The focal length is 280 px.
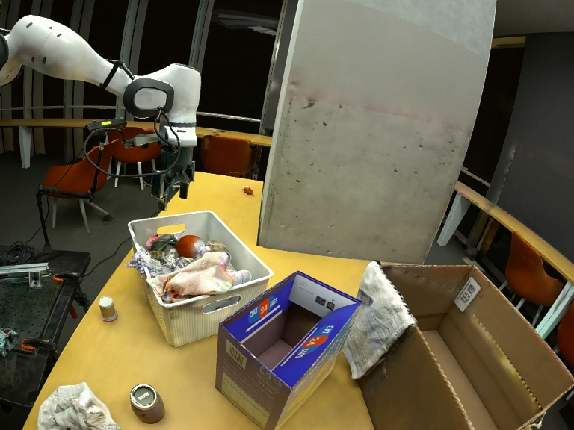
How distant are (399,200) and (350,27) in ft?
2.177

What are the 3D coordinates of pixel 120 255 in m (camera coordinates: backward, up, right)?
(-1.929, -0.322, -1.315)

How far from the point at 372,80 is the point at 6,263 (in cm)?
139.2

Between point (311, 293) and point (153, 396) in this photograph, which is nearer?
point (153, 396)

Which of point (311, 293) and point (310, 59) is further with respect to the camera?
point (310, 59)

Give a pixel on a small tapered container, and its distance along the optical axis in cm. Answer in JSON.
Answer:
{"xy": [104, 302], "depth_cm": 58.3}

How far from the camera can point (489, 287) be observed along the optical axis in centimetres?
60.6

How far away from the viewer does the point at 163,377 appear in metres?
0.507

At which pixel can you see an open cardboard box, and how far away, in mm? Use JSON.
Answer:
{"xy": [303, 346], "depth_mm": 453}

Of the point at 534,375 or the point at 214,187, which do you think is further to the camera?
the point at 214,187

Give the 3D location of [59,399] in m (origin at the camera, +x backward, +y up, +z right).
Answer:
(-0.333, -0.363, -0.448)

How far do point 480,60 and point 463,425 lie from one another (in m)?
1.160

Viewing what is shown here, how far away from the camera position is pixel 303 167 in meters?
0.959

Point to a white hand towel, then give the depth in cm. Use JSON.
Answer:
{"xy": [376, 310], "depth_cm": 53.4}

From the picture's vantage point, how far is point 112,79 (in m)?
0.521

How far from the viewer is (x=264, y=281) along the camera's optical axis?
675 mm

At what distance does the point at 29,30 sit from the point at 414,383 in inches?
38.81

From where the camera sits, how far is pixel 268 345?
64.1 cm

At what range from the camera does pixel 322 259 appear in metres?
1.096

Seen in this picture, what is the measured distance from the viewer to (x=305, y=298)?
587 mm

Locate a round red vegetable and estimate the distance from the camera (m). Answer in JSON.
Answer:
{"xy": [185, 246], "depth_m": 0.686}

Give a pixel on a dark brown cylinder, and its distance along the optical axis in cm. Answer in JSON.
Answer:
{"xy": [146, 402], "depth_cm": 38.7}
